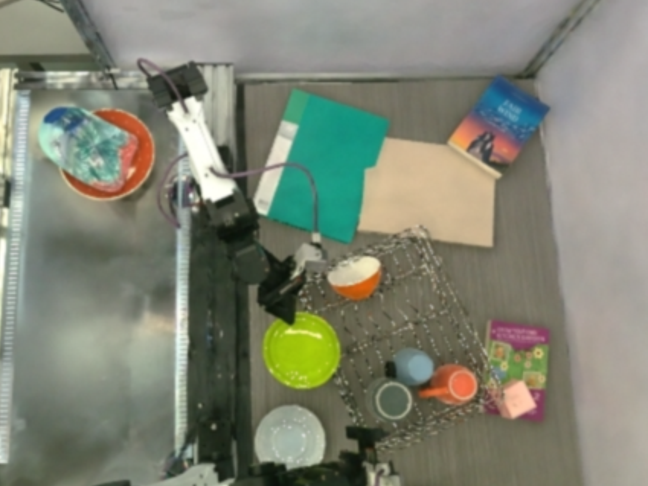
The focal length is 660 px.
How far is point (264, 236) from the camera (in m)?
1.499
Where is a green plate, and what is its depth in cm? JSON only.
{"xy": [302, 361], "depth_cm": 128.9}
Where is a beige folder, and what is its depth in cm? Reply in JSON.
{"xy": [420, 191], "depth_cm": 152.0}
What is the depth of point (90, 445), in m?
1.394
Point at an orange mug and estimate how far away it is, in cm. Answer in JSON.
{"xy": [461, 390], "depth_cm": 131.3}
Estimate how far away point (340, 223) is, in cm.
150.0
